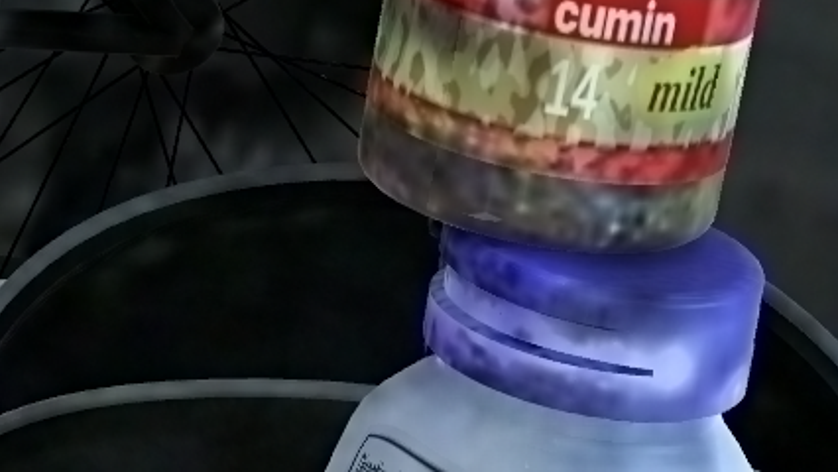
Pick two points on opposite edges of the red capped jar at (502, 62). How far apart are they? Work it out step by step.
Real size ≈ 4.5 cm
Endpoints: (375, 38), (737, 107)
Size in the image = √((737 - 375)² + (107 - 38)²) = 369 px
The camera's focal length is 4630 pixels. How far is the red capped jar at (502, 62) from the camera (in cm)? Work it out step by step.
Depth = focal length · real size / size in the image = 4630 · 4.5 / 369 = 56.5 cm
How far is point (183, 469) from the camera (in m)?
0.707
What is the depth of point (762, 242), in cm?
152.2
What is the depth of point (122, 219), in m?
0.773
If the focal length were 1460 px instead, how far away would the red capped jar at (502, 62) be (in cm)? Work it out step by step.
Depth = focal length · real size / size in the image = 1460 · 4.5 / 369 = 17.8 cm
